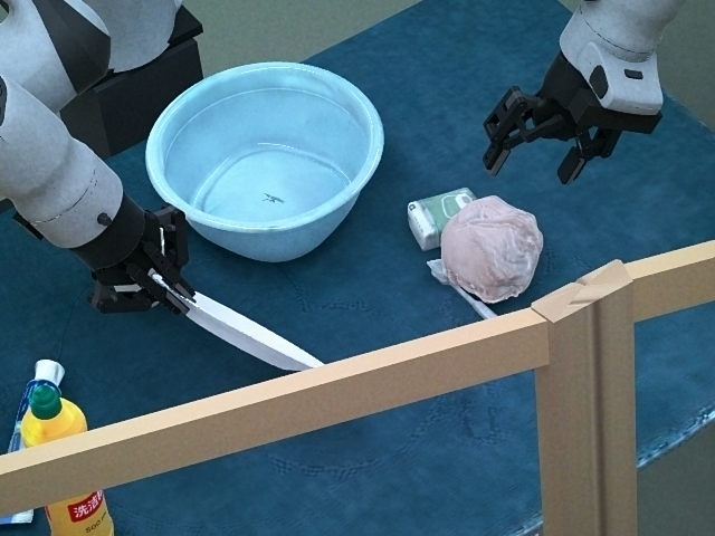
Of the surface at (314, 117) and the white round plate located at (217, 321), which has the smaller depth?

white round plate located at (217, 321)

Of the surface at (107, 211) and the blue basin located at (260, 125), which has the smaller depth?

surface at (107, 211)

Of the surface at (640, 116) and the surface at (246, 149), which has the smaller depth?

surface at (640, 116)

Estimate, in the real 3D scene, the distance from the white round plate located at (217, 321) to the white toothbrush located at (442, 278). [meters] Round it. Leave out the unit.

0.3

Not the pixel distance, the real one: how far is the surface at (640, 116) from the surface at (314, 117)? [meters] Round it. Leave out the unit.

0.5

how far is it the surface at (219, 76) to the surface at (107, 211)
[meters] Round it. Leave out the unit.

0.5

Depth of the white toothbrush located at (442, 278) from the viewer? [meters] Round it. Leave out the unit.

2.6

